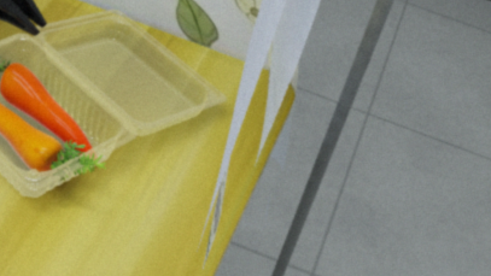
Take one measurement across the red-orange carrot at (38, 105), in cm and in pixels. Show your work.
Real span ≈ 3.4 cm
Edges: (28, 115), (50, 94)
Span in the image = √((50 - 28)² + (115 - 94)²) = 30 px
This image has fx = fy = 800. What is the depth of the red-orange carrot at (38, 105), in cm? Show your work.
Depth = focal length × real span / span in the image = 800 × 3.4 / 30 = 90.7 cm
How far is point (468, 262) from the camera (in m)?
1.906
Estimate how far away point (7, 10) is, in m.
0.854
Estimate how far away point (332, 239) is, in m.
1.872
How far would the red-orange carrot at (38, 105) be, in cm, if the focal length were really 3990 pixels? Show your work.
Depth = focal length × real span / span in the image = 3990 × 3.4 / 30 = 452.2 cm
